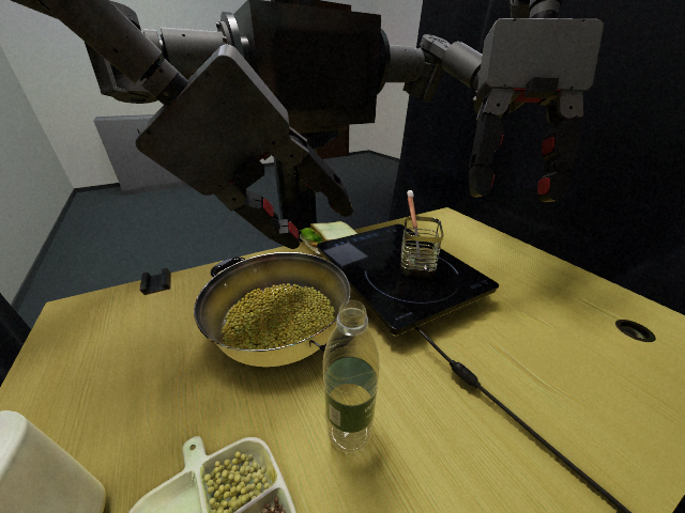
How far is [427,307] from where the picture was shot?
20.88 inches

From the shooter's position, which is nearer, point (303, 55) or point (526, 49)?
point (526, 49)

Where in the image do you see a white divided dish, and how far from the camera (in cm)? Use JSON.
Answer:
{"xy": [193, 486], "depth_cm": 33.2}

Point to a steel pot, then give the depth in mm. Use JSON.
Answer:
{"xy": [297, 268], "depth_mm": 644}

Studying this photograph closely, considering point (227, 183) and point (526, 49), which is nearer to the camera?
point (227, 183)

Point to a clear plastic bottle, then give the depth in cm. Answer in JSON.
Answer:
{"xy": [347, 388], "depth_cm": 29.0}

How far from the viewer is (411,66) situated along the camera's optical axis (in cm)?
82.9

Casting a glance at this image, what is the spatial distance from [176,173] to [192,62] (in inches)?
14.16

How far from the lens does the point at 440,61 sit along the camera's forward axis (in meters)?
0.838

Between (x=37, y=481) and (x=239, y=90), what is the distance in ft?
1.383

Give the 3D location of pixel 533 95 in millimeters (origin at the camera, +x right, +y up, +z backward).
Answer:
(330, 279, -488)

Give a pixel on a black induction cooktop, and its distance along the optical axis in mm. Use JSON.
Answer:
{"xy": [419, 298], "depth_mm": 551}

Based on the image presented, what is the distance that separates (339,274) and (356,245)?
0.171 meters

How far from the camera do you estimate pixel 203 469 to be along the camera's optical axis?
1.109 ft

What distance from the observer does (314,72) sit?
67.2 cm

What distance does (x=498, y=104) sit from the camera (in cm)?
50.5

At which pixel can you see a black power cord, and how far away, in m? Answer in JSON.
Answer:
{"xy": [457, 367], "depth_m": 0.447}

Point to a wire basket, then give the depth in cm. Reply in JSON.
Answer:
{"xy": [410, 269], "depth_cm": 60.0}

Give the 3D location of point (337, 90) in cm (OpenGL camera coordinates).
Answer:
(-1.2, 42.3, -71.7)

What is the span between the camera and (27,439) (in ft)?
0.774

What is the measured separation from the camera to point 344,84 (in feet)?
2.356

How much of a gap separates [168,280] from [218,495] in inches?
19.39

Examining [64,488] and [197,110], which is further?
[197,110]
